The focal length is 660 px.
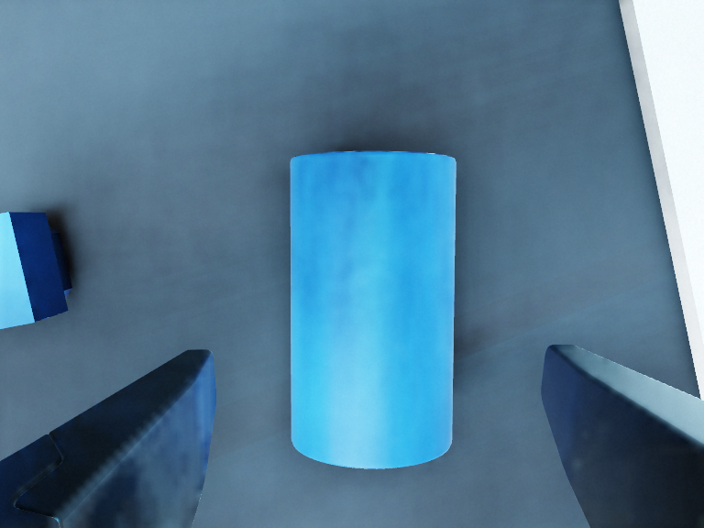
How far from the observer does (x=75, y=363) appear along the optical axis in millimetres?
149

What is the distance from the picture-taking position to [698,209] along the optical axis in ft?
0.480

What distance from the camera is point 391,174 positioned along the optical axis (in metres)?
0.117

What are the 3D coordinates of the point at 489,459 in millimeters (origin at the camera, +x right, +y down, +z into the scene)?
(32, 46, 155)

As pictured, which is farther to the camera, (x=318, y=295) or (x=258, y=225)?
(x=258, y=225)

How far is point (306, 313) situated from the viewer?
12.4 centimetres

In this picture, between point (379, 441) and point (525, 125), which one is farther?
point (525, 125)

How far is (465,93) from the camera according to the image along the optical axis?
14.9 centimetres

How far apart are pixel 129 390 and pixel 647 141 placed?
0.408 ft

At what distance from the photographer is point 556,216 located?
0.497 feet

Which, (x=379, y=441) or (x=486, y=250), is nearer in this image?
(x=379, y=441)

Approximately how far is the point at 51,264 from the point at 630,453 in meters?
0.112

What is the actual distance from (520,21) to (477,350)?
0.075 metres

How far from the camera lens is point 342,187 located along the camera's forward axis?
4.63 inches

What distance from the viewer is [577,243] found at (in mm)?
152

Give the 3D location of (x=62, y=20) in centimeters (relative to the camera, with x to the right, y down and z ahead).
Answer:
(-6.3, -5.3, 14.4)

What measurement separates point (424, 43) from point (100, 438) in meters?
0.110
